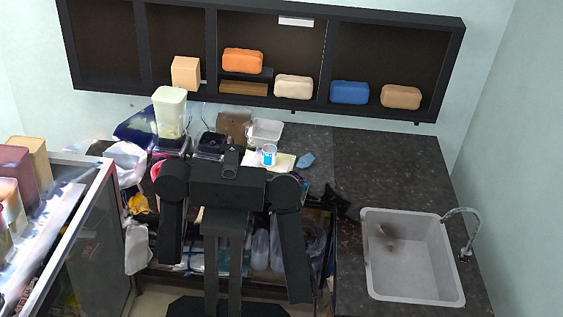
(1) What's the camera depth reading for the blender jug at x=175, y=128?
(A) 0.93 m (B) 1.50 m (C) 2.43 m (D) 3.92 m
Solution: (C)
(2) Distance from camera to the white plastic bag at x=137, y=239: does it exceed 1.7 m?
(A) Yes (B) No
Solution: (A)
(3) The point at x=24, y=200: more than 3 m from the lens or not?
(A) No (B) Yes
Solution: (A)
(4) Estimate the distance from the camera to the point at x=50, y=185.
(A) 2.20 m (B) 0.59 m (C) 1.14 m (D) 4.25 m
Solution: (A)
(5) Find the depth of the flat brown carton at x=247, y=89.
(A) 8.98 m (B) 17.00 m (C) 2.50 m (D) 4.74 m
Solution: (C)
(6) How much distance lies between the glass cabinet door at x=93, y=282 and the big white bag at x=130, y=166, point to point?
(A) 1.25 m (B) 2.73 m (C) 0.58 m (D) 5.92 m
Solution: (C)
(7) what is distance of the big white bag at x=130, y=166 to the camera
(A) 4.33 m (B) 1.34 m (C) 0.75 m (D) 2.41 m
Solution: (D)
